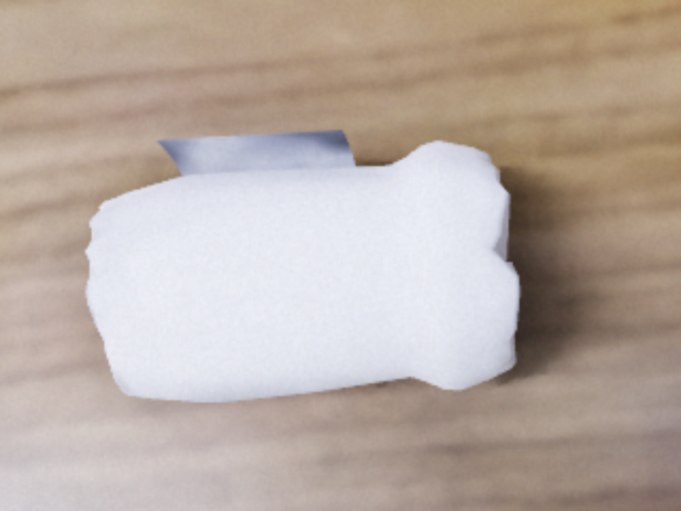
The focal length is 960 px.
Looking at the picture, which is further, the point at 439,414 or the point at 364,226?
the point at 439,414

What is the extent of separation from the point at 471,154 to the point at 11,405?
0.272 feet

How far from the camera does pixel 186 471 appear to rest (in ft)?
0.50

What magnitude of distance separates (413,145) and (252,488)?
0.199 feet

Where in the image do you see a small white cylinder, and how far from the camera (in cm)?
[192,303], 12.7 cm

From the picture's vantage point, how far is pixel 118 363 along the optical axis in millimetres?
132

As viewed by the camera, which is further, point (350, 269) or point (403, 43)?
point (403, 43)

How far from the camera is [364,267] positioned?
0.12 metres

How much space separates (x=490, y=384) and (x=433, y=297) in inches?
1.29

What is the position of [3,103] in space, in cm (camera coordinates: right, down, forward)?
(-5.4, -2.4, 16.8)

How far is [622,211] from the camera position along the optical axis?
0.15m

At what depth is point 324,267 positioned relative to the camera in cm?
12.5

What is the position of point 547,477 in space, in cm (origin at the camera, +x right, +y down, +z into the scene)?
(3.2, 3.5, 14.4)

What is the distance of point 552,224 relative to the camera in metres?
0.15

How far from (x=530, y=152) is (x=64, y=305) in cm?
7.9

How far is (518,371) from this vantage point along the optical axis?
0.15m

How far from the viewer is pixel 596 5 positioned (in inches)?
6.32
